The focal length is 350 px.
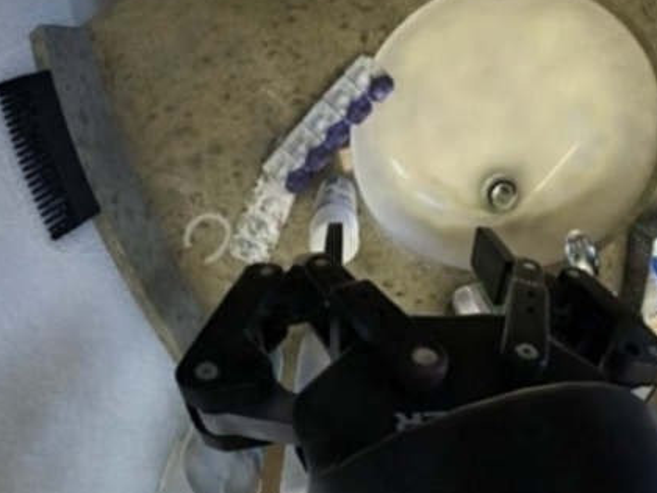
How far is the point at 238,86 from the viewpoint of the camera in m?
0.308

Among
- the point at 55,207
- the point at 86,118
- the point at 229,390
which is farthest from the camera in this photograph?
the point at 86,118

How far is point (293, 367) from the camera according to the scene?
0.458 metres

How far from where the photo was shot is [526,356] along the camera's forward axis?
0.070 m

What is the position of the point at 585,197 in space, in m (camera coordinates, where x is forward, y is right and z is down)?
(0.428, 0.382, -0.075)

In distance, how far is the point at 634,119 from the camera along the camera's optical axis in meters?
0.345

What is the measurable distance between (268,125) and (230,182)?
70 mm

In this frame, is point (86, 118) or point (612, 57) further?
point (612, 57)

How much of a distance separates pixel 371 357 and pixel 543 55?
19.42 inches

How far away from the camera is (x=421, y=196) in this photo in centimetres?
48.2

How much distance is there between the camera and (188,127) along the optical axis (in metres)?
0.326

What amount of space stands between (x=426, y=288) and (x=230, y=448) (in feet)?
1.128

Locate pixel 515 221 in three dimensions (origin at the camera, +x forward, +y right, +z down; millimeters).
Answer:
(494, 288, -40)

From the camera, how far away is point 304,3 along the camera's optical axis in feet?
0.890

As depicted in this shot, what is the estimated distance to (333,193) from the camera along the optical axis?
289 millimetres

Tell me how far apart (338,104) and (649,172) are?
0.429 m

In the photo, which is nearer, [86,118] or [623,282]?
[86,118]
